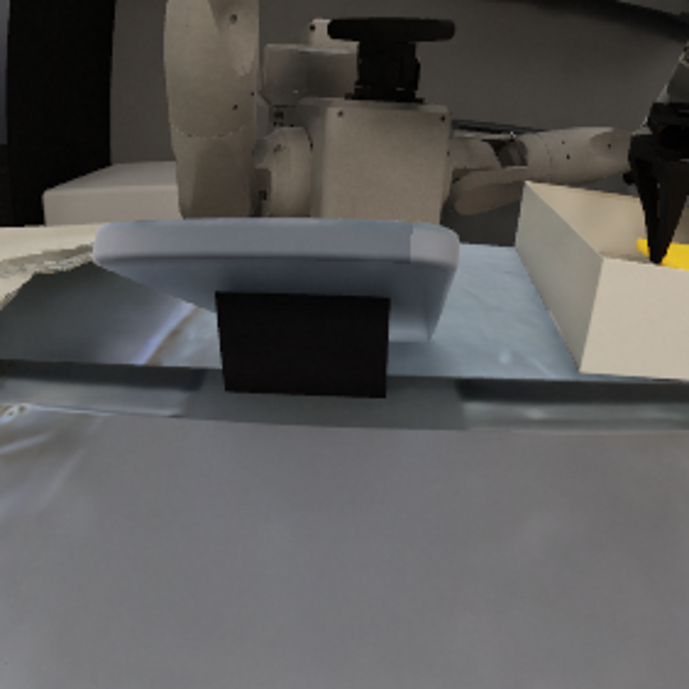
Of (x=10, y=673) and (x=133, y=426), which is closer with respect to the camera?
(x=10, y=673)

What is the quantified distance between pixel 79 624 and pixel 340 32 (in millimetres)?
751

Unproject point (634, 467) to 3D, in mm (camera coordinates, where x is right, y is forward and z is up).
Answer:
(74, 123, -33)

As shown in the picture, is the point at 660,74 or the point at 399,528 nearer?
the point at 399,528

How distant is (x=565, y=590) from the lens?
0.09 metres

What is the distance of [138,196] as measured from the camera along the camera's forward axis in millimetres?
1567

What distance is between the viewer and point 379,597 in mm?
96

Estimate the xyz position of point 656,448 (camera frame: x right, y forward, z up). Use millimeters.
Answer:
(85, 130, -29)

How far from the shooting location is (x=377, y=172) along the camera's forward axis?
0.71 meters

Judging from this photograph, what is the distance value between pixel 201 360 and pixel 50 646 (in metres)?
0.19

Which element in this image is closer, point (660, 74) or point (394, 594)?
point (394, 594)

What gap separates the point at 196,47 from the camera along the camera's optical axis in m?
0.52

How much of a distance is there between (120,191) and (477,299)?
1526 millimetres

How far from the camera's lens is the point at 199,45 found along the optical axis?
1.681 ft

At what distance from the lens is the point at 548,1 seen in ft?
5.29

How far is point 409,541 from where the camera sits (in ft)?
0.35

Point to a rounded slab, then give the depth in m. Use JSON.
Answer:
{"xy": [289, 311], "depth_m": 0.152}

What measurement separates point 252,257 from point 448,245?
40mm
